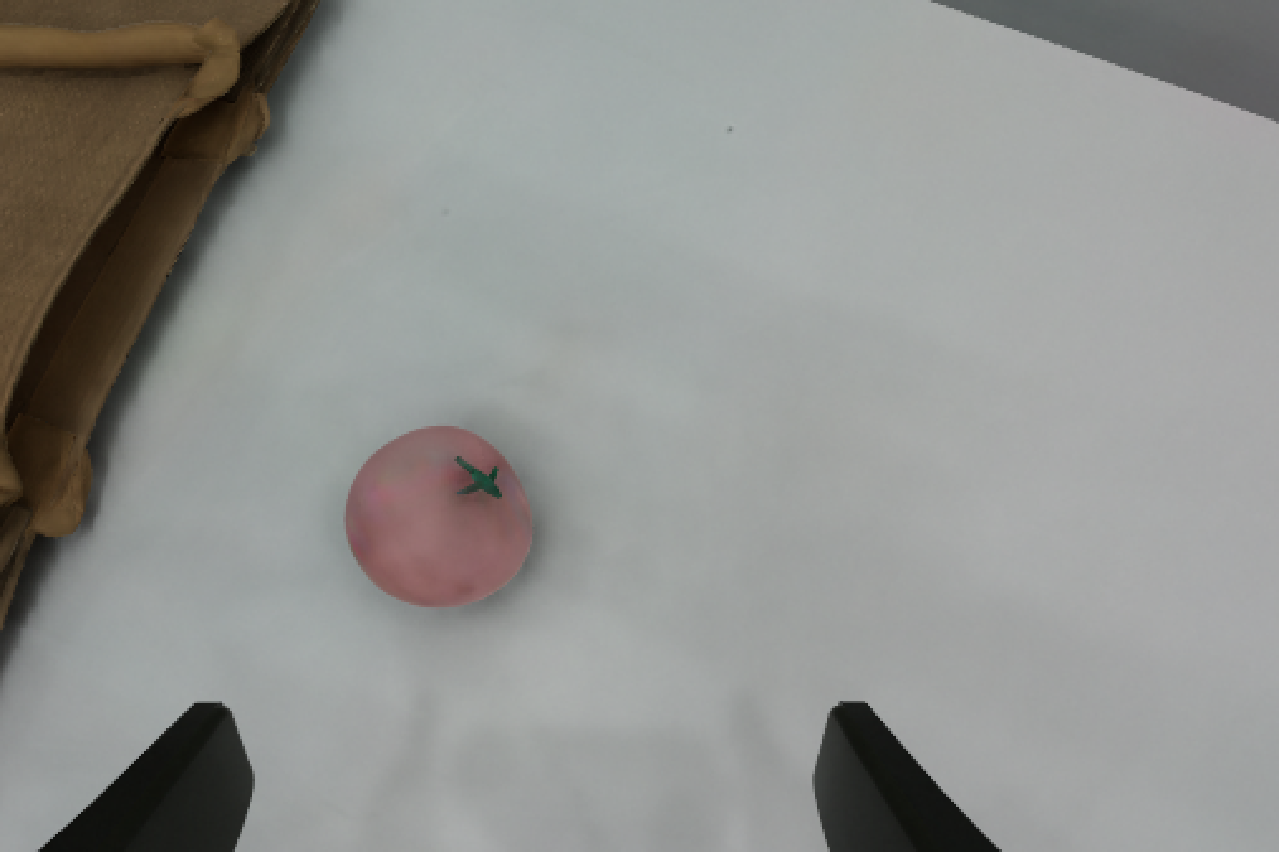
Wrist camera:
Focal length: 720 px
- width across the round pinkish-red toy near x=437, y=495: 0.060 meters.
- measured depth of the round pinkish-red toy near x=437, y=495: 0.220 meters.
